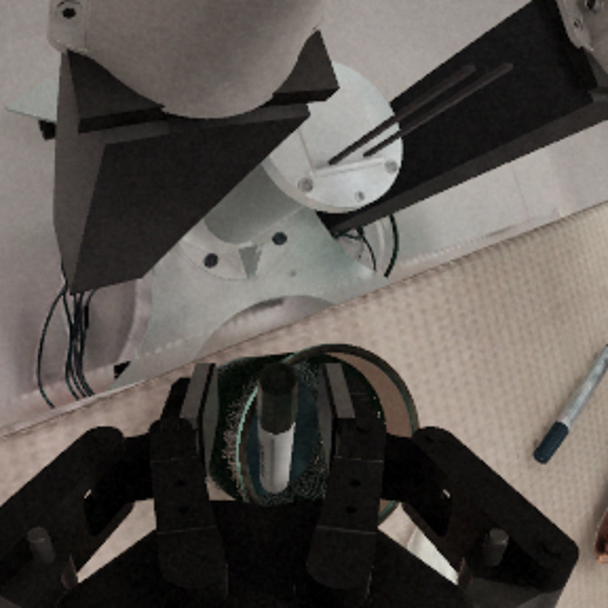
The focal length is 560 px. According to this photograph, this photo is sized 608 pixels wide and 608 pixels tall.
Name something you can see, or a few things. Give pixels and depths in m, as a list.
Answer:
- white marker (269, 446): 0.236 m

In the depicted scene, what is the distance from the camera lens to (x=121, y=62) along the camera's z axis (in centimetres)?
27.7

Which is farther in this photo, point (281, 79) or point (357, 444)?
point (281, 79)

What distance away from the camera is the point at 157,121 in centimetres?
31.8

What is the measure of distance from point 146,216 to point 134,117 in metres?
0.23

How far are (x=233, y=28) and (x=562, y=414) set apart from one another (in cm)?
38.0

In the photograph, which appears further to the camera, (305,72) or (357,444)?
(305,72)

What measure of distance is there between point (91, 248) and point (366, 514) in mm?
551

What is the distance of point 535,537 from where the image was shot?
0.353ft

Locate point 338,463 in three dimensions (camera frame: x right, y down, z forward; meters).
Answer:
(0.008, 0.037, 0.126)

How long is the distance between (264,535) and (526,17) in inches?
25.53

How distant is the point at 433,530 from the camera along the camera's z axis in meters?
0.14

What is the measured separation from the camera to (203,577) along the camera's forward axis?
0.292 feet

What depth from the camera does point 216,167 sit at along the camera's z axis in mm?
428

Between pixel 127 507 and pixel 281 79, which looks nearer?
pixel 127 507

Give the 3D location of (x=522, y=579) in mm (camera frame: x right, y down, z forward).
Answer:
(48, 59, 105)

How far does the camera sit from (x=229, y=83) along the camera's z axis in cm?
29.0

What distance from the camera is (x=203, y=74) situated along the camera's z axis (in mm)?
278
